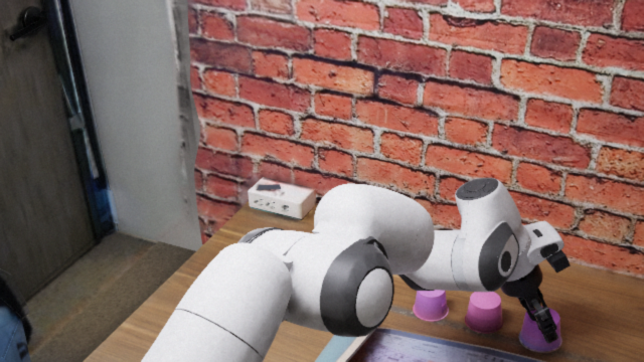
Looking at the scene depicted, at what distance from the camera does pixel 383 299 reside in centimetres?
93.1

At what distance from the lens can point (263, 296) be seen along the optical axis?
2.869 ft

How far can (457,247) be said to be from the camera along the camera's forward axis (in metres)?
1.269

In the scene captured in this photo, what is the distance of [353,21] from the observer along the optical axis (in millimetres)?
1654

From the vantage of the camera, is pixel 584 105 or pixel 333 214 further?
pixel 584 105

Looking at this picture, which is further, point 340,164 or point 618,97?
point 340,164

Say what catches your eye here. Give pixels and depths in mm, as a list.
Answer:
- cup [486,319]: 1506 mm
- white box [261,197]: 1880 mm

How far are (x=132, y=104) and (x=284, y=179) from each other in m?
1.274

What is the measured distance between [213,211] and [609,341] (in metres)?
1.009

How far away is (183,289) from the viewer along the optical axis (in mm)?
1669

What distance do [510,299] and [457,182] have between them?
0.266 metres

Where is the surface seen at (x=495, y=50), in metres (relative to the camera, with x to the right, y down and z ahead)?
(0.323, -0.242, 1.545)

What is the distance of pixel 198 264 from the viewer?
1.736 metres

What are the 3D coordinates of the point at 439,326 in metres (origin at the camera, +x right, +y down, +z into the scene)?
(0.217, 0.269, 1.539)

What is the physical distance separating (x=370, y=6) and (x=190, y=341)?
0.957 meters

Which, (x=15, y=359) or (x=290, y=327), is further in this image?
(x=15, y=359)

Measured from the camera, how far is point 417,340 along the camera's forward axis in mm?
1498

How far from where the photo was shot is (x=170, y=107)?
294.6 cm
